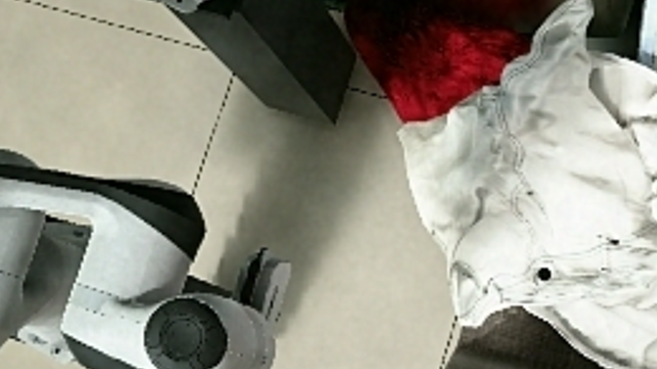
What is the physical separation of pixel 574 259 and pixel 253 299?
528 millimetres

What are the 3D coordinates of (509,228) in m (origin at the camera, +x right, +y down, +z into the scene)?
(0.230, 0.056, 1.710)

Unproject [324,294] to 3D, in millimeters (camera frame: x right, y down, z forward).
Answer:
(-7, 201, 2470)

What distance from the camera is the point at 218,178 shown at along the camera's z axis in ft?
8.371

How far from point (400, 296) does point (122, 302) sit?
50.44 inches

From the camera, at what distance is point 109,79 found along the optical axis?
103.64 inches

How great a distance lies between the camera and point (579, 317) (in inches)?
68.19

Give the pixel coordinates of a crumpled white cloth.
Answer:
(494,178)

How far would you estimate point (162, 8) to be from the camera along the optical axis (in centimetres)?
263.8

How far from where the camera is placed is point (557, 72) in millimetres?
1668

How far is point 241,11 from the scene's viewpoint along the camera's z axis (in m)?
1.858

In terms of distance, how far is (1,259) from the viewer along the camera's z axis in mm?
1440

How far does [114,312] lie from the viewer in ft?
3.929
